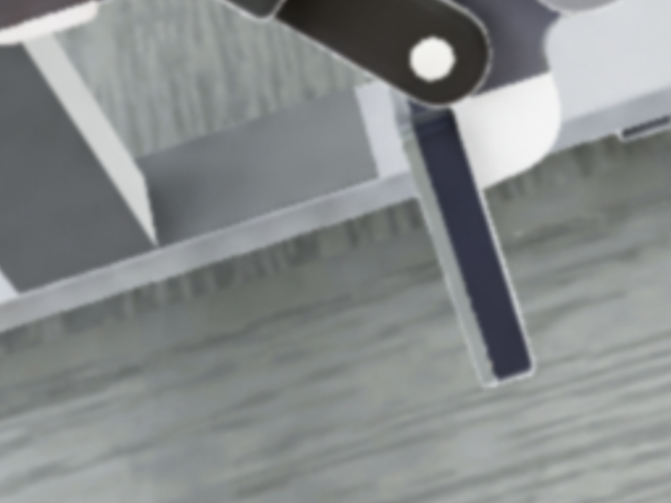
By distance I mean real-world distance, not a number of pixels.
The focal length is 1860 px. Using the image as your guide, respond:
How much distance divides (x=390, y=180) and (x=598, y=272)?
0.511 ft

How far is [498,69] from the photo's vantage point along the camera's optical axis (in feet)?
0.725

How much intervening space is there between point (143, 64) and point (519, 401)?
0.424 m

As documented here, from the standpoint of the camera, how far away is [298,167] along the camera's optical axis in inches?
47.47

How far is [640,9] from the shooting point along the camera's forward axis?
3.966ft

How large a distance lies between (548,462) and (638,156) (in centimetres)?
23.3

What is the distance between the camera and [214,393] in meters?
1.256

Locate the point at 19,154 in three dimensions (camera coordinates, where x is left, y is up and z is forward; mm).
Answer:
(186, 57, 1095)

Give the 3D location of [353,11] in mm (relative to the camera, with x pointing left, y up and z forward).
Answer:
(-2, 27, 213)

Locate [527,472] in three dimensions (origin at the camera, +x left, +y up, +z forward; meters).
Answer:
(-0.120, -0.139, 1.170)

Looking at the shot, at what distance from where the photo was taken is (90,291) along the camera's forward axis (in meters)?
1.220

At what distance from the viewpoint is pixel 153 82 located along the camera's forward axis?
1414mm

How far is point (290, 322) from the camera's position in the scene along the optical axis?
127.1 centimetres

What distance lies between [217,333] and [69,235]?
0.512ft

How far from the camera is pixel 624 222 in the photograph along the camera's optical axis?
49.16 inches

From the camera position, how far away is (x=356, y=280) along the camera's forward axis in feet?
4.187
